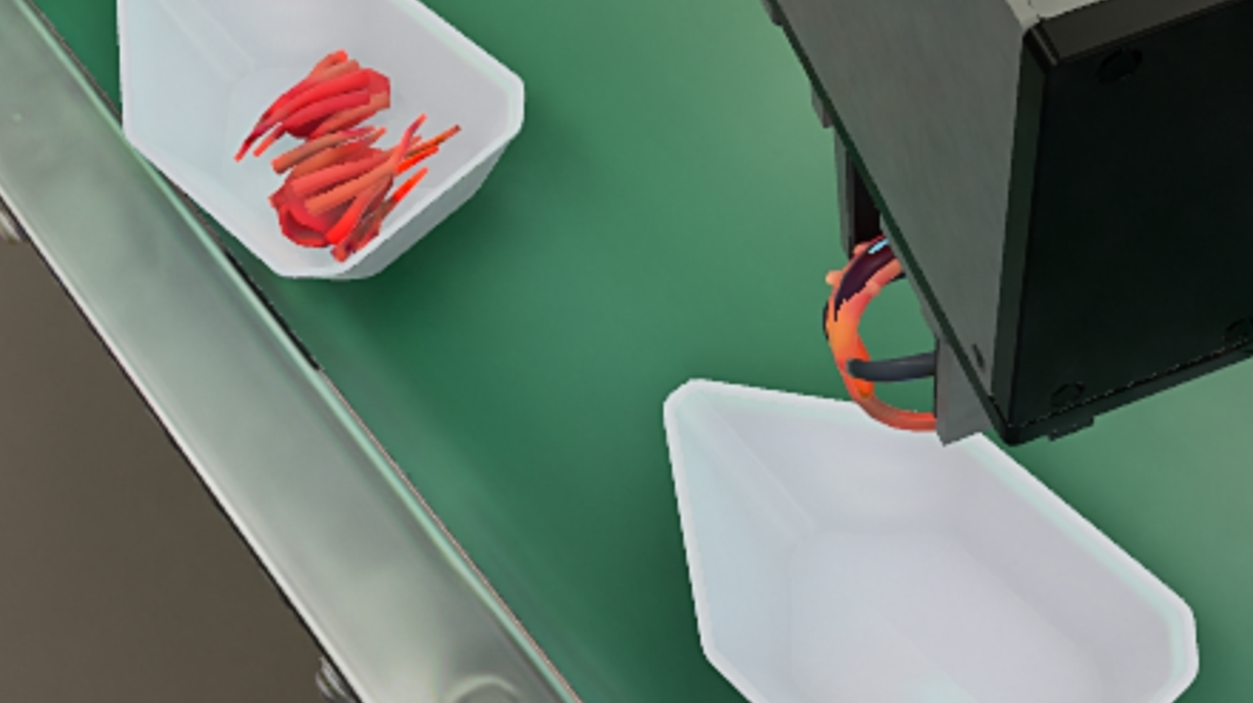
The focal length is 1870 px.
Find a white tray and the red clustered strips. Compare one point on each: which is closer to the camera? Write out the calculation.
White tray: pixel (1015, 673), depth ≈ 42.8 cm
Red clustered strips: pixel (337, 81), depth ≈ 51.5 cm
Compare the depths: 42.8 < 51.5
Closer to the camera: white tray
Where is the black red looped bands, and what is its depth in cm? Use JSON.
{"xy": [861, 271], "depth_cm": 37.0}
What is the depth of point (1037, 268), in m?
0.226
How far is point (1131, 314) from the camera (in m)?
0.245
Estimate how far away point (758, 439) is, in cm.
44.5
